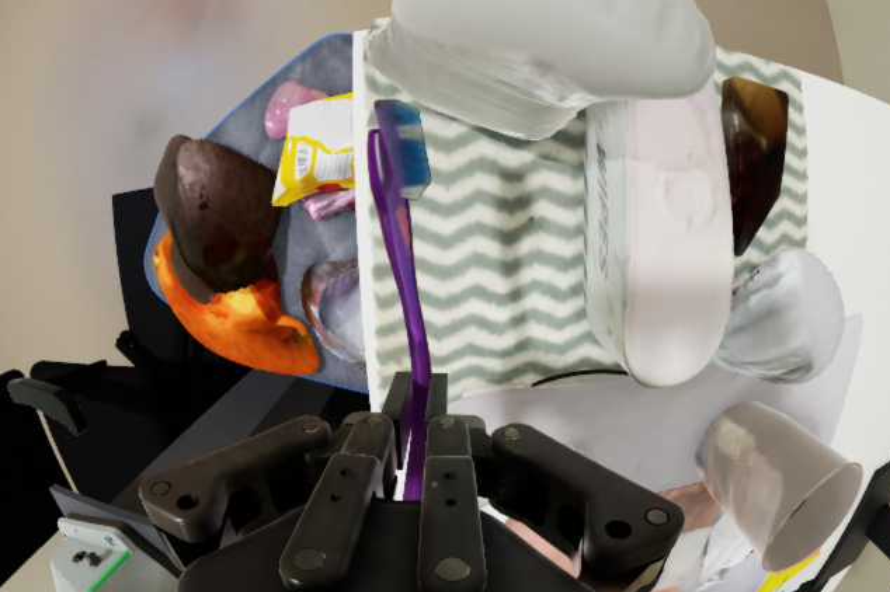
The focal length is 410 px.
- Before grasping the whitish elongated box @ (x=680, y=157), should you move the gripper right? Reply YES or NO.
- YES.
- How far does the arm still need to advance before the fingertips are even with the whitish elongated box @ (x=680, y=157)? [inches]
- 0.9 inches.
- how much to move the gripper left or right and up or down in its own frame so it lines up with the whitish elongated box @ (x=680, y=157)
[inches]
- Right: 4.6 inches; up: 3.9 inches.
